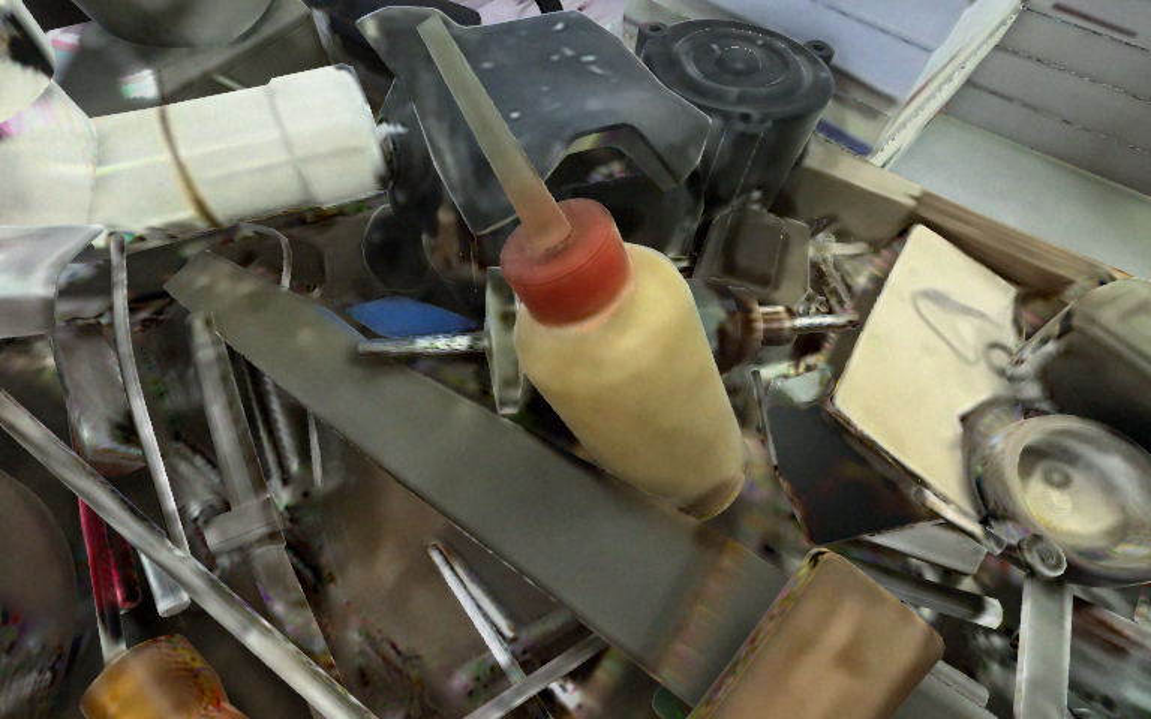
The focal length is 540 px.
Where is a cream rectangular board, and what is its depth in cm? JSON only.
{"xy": [947, 333], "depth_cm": 19.6}
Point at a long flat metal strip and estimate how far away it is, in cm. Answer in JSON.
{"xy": [589, 568], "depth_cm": 13.2}
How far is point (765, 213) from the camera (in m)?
0.218
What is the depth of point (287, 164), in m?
0.189
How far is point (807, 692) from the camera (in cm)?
9.6
